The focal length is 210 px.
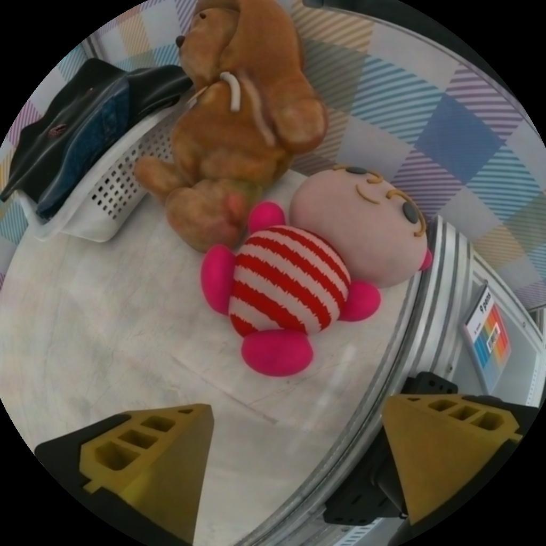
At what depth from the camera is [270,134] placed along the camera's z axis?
15.9cm

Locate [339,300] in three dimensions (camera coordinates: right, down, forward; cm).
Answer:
(4.1, 1.7, 12.3)

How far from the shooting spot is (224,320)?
0.187m

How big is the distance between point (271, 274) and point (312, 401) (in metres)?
0.131

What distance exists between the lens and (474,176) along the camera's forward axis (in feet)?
0.484

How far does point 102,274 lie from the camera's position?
197 millimetres

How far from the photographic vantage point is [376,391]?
0.600 ft

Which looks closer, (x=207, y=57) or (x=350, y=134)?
(x=207, y=57)

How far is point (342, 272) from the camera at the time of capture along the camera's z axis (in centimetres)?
12.9

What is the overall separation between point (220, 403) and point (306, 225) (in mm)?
175

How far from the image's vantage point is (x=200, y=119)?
0.130 metres

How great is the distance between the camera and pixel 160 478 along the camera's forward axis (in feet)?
0.089

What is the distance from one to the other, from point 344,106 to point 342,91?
20mm

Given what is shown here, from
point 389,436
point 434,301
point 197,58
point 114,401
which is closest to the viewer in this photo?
point 389,436

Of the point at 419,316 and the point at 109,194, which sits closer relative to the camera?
the point at 109,194

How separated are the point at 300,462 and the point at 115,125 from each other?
36.4cm

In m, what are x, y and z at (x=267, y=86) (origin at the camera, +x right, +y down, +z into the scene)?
(-0.005, -0.163, 0.129)
